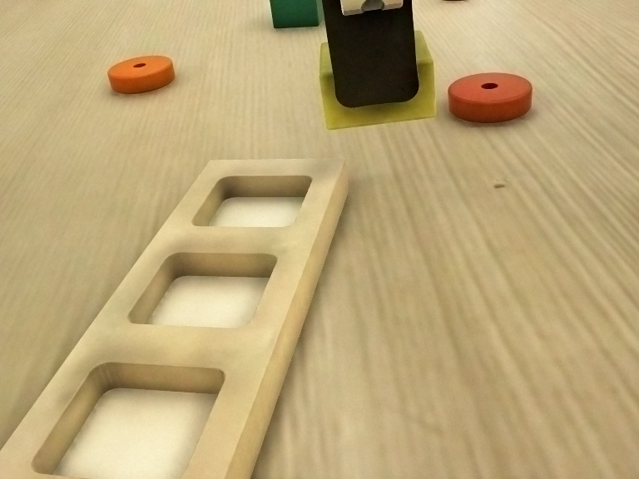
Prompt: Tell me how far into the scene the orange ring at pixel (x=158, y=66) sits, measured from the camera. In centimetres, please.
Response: 40.2 centimeters

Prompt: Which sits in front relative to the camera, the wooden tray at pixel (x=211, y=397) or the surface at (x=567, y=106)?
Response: The wooden tray at pixel (x=211, y=397)

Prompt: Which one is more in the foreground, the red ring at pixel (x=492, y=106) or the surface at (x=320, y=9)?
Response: The red ring at pixel (x=492, y=106)

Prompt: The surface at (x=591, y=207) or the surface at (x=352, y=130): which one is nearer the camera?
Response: The surface at (x=591, y=207)

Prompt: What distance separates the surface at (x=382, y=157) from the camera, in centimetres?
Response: 29.7 centimeters

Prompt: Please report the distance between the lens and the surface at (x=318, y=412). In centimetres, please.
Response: 17.9 centimeters

